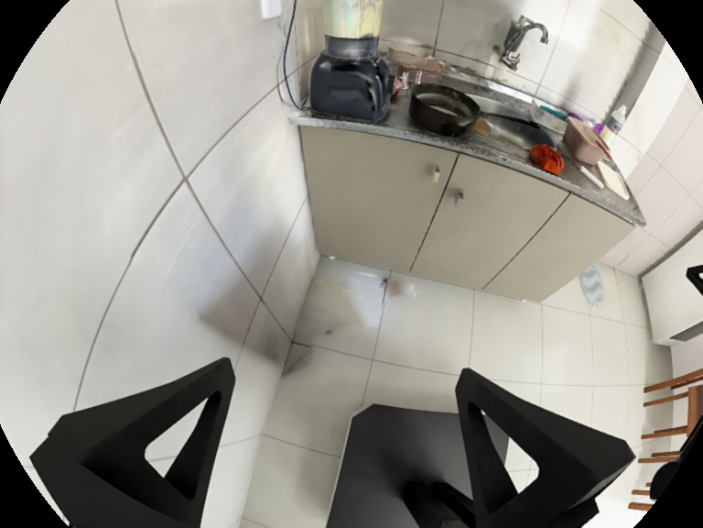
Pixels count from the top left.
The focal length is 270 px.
How far back from the lens is the black blender near x=362, y=82 (mm)?

About 505 mm.

How far are the dark pot near x=427, y=112 and the light blue-grey floor rag near x=591, y=296 from each other (mm)?

About 1681 mm apart.

Which of these is closer to the viewer: the dark pot near x=427, y=112 or the light blue-grey floor rag near x=591, y=296?

Should be the dark pot.

I need to know which is nearer the camera, pixel x=344, y=239 or the pink container near x=575, y=143.

Going with the pink container near x=575, y=143.

is the camera less than 500 mm away from pixel x=399, y=412
True or false?

False.

